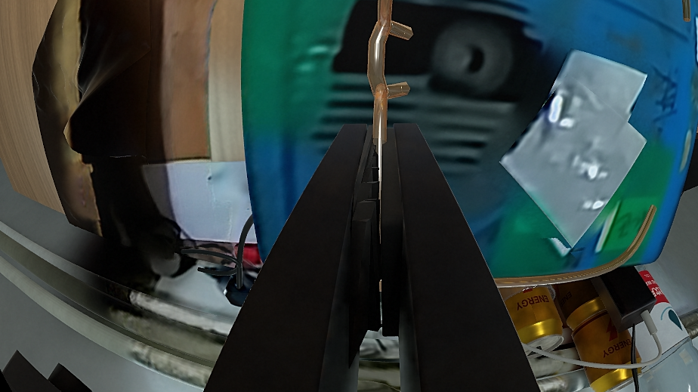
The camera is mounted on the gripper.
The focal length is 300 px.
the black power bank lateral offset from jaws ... 236 mm right
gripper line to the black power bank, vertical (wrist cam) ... 150 mm down
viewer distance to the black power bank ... 191 mm
